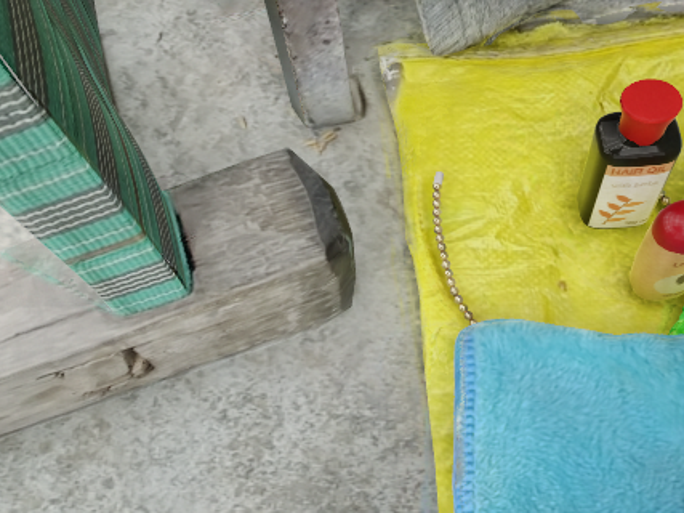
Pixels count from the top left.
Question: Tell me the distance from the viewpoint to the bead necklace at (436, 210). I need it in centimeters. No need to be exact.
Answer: 48 cm

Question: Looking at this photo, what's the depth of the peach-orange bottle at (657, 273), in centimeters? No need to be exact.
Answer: 44 cm

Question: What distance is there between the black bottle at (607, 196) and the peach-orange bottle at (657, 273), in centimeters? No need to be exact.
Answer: 5 cm

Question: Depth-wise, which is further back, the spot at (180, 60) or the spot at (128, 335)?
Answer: the spot at (180, 60)

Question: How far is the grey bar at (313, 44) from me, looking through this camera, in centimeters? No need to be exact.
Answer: 48 cm

